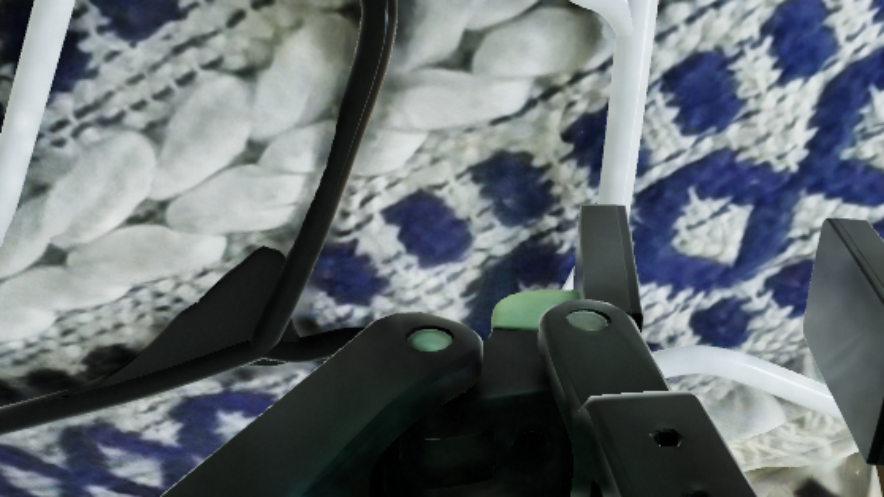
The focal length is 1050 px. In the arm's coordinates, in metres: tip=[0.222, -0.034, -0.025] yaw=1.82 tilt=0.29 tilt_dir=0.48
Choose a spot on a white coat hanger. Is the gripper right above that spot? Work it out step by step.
White coat hanger: pixel (617, 170)
Spot straight below the gripper: (668, 96)
Gap right in the image ≈ -0.010 m
Gap up in the image ≈ -0.009 m
Image right, in the arm's axes = (cos(yaw), sin(yaw)) = (cos(1.82), sin(1.82)) = (-0.247, 0.969)
Image up, in the arm's axes = (-sin(yaw), cos(yaw)) = (-0.969, -0.247)
Move = gap right · image right + gap up · image up = -0.010 · (-0.247, 0.969) + (-0.009) · (-0.969, -0.247) = (0.011, -0.007) m
New position = tip + move = (0.222, -0.034) + (0.011, -0.007) = (0.233, -0.041) m
Distance to move = √(0.011² + (-0.007)²) = 0.013 m
Lined up (within 0.02 m)? 0.013 < 0.02, so yes
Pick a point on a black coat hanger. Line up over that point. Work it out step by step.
Black coat hanger: pixel (243, 322)
Spot straight below the gripper: (668, 96)
Gap right in the image ≈ -0.090 m
Gap up in the image ≈ -0.057 m
Image right, in the arm's axes = (cos(yaw), sin(yaw)) = (cos(1.82), sin(1.82)) = (-0.247, 0.969)
Image up, in the arm's axes = (-sin(yaw), cos(yaw)) = (-0.969, -0.247)
Move = gap right · image right + gap up · image up = -0.090 · (-0.247, 0.969) + (-0.057) · (-0.969, -0.247) = (0.077, -0.073) m
New position = tip + move = (0.222, -0.034) + (0.077, -0.073) = (0.299, -0.107) m
Distance to move = √(0.077² + (-0.073)²) = 0.106 m
Lined up already (within 0.02 m)? 0.106 ≥ 0.02, so no
